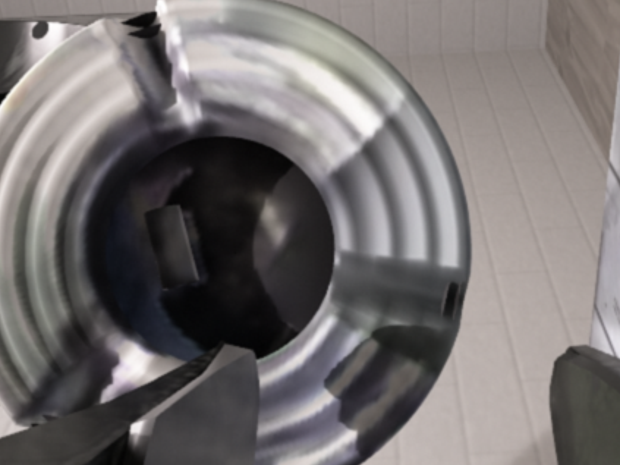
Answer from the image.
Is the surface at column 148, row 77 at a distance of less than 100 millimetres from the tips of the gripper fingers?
yes

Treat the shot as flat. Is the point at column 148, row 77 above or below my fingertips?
above

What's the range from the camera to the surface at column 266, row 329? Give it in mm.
161 millimetres

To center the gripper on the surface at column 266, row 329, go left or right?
left

